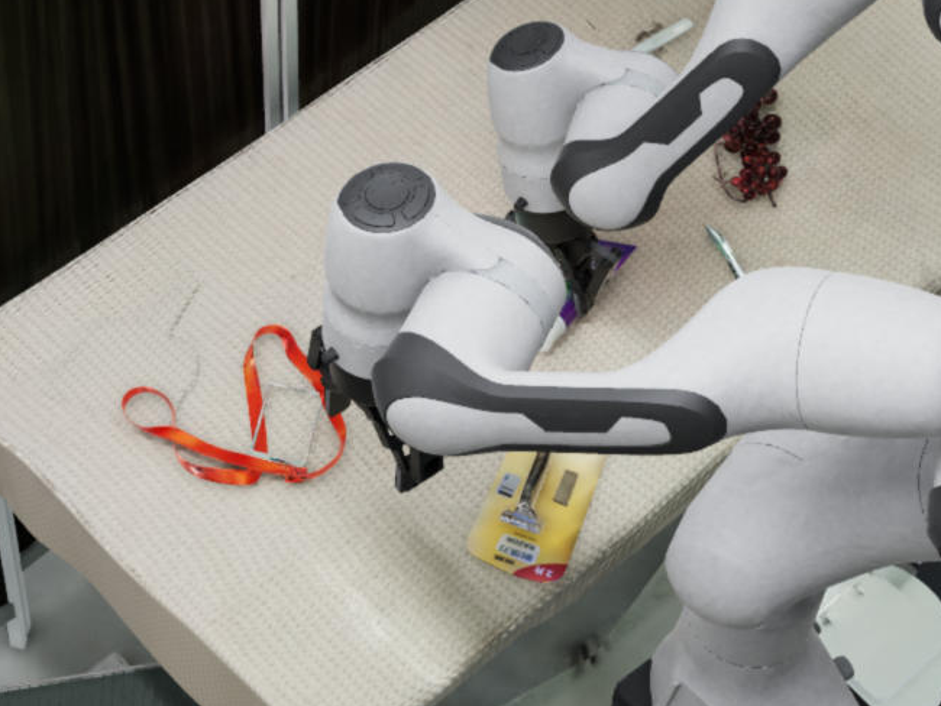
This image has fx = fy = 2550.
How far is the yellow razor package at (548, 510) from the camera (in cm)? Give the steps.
Physical span ~ 9.6 cm
Edge pixels: (489, 489), (583, 523)
Span in pixels = sqrt((583 - 489)**2 + (523 - 489)**2) = 100 px
Depth = focal length * physical span / span in pixels = 2550 * 9.6 / 100 = 244.8 cm
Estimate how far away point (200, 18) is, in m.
2.624
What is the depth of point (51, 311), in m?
2.539
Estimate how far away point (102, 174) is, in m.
2.652
